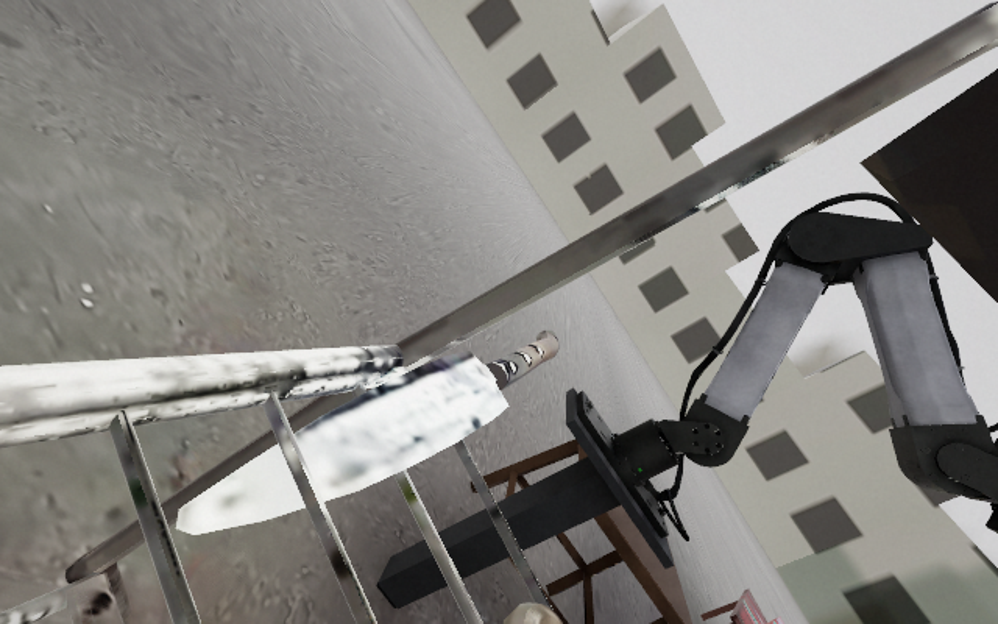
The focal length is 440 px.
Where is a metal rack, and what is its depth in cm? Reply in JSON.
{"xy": [272, 381], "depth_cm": 15.2}
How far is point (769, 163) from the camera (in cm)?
19.4
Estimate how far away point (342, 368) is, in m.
0.19
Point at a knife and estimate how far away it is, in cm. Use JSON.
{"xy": [393, 432], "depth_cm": 19.3}
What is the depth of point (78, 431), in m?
0.10
